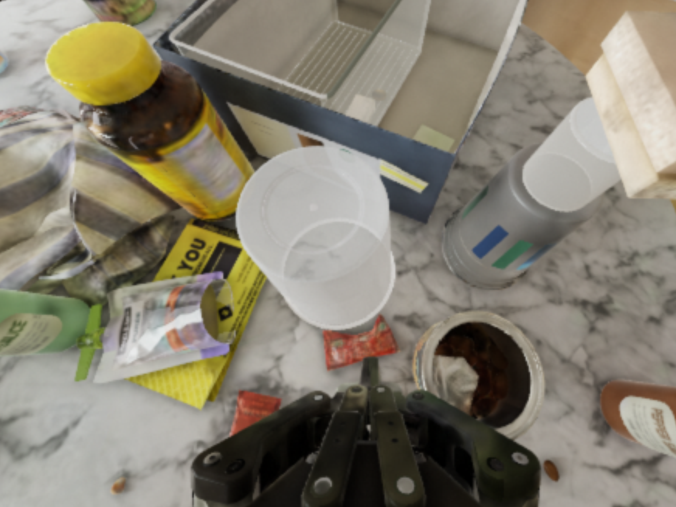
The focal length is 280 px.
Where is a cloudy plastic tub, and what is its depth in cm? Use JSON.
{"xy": [304, 222], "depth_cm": 15.6}
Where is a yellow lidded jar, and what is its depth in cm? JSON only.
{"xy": [179, 117], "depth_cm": 19.4}
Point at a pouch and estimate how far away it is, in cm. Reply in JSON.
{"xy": [188, 309], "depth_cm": 22.7}
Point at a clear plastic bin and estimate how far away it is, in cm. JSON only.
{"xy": [281, 8], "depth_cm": 32.1}
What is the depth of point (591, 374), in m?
0.257
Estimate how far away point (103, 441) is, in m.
0.231
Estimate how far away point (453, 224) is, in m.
0.286
